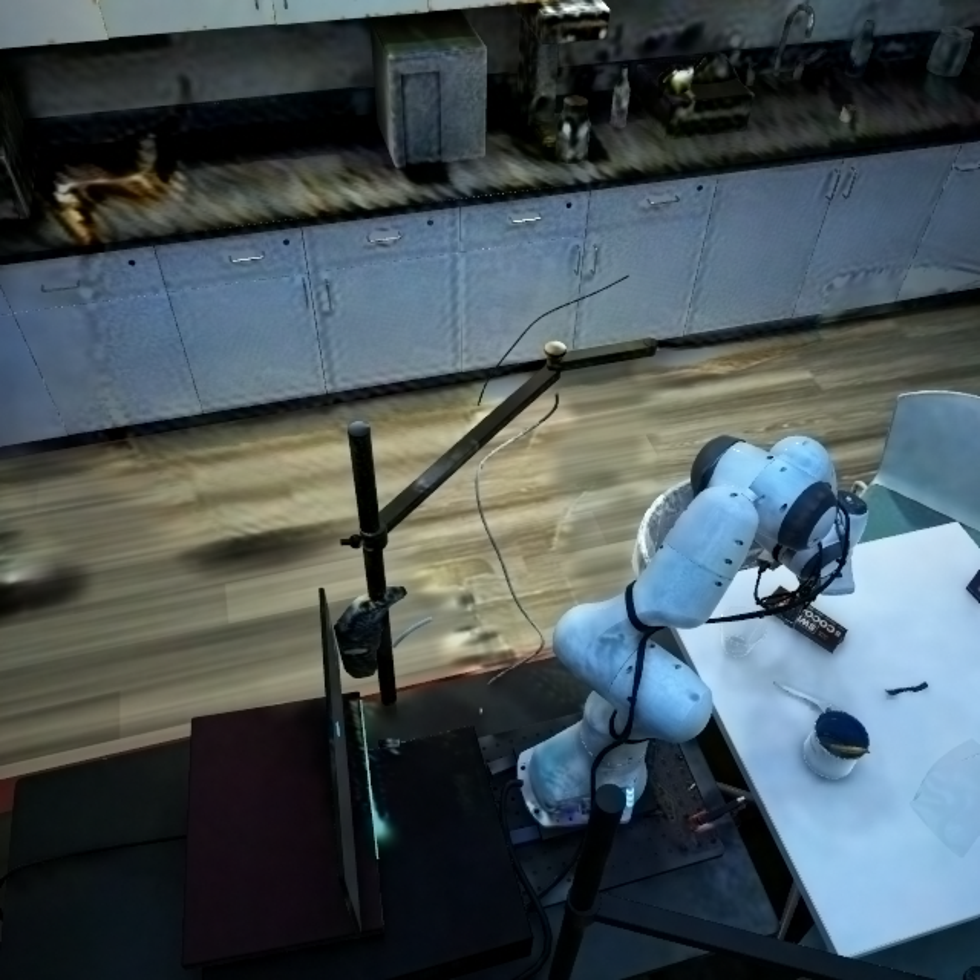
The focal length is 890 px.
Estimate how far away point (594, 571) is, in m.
2.858
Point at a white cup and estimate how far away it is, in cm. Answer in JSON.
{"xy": [819, 758], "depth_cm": 162.7}
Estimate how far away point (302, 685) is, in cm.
256.4
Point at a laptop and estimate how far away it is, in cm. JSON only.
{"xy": [303, 856], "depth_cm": 138.0}
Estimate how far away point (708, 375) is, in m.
3.521
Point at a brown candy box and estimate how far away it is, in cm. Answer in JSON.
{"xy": [829, 636], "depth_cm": 184.4}
